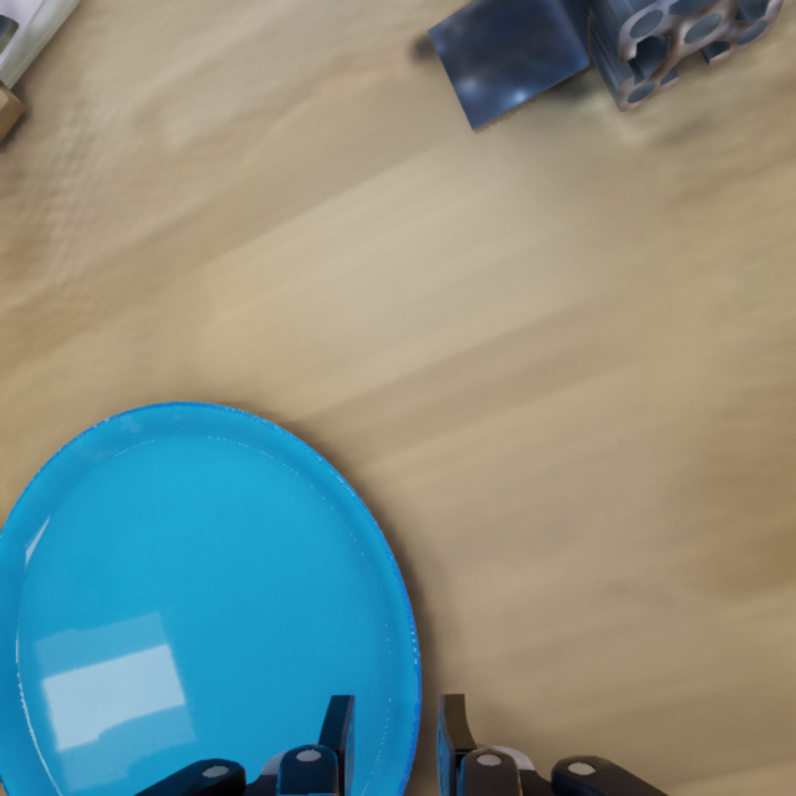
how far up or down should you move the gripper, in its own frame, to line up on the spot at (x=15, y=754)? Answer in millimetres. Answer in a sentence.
The up/down offset of the spot at (x=15, y=754) from the tool axis, in the tool frame, is 35 millimeters down.
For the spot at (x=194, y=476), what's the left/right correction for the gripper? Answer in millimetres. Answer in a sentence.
Taken left-right from the claw, the spot at (x=194, y=476) is located 72 millimeters to the left.
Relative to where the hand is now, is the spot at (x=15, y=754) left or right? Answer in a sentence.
To line up with the spot at (x=15, y=754), the gripper must shift left.
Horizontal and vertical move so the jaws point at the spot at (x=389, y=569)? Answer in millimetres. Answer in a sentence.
Before approaching the spot at (x=389, y=569), the arm must first move 2 millimeters to the left and 41 millimeters up.
